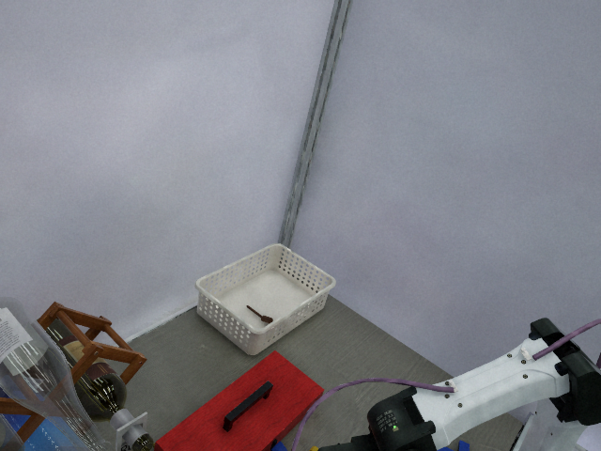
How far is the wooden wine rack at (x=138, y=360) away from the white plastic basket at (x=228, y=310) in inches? 11.2 in.
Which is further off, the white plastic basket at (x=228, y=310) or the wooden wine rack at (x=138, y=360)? The white plastic basket.
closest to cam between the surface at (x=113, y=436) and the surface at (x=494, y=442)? The surface at (x=113, y=436).
